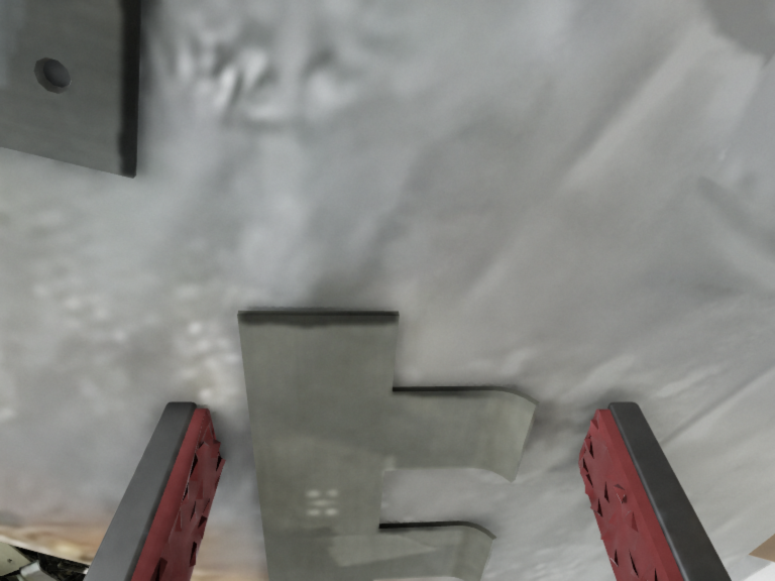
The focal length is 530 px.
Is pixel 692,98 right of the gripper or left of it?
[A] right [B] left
A
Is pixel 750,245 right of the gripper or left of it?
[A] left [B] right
B
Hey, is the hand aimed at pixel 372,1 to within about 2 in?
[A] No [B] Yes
A
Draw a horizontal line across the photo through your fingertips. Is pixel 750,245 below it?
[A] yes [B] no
B
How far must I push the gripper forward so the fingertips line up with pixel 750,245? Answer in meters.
0.009 m
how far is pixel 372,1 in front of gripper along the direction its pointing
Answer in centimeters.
0.6 cm
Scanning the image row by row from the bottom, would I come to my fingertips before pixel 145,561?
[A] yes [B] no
B
